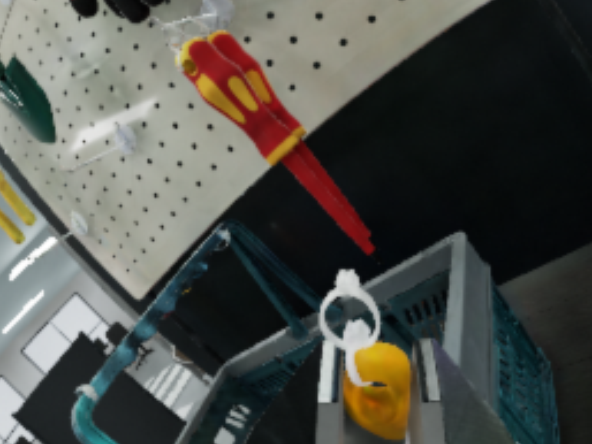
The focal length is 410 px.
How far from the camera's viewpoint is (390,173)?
39.7 cm

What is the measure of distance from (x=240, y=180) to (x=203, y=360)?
396 millimetres

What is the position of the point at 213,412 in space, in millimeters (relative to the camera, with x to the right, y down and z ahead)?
(-89, 187, 373)

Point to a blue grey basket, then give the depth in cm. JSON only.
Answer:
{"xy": [270, 357], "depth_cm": 37.8}

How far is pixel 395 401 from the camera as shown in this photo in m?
0.103

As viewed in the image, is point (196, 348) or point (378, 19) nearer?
point (378, 19)

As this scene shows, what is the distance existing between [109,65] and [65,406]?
164.3 centimetres

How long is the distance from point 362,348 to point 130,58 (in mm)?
383

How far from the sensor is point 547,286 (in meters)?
0.355

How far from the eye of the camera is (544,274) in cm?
37.1

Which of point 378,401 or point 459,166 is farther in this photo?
point 459,166

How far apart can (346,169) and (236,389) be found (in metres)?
0.259

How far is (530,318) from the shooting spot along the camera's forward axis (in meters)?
0.339

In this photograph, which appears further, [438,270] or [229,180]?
[229,180]

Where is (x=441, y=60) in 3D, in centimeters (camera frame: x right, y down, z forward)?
(12.1, -14.6, 32.5)

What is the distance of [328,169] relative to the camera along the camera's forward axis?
0.421 metres

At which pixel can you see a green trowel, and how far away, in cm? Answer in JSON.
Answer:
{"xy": [19, 93], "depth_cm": 32.3}

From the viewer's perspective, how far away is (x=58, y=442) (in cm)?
134.5

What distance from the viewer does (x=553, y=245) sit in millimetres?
361
